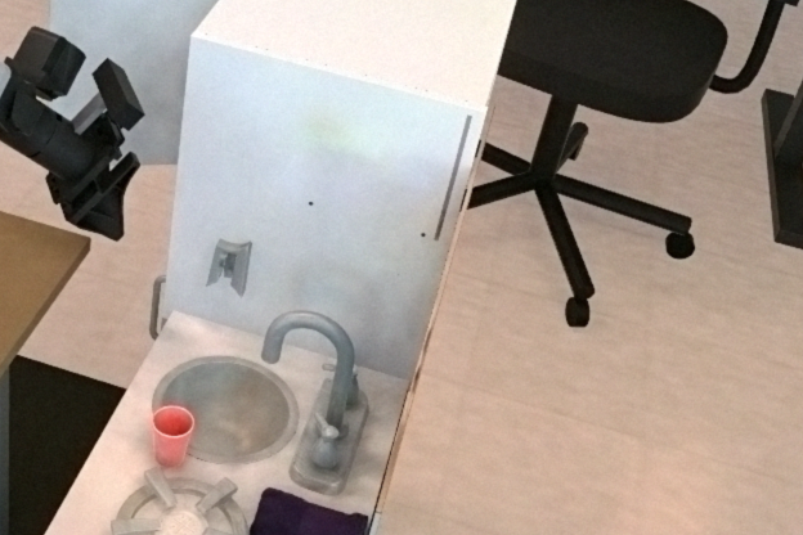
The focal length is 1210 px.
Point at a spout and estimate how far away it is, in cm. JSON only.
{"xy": [276, 340], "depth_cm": 125.4}
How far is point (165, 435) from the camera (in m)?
1.22
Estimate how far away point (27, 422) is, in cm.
193.9
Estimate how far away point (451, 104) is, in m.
1.20
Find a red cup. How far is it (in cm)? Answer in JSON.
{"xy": [176, 434], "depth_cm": 127.1}
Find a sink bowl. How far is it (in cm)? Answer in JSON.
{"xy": [250, 416], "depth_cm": 139.3}
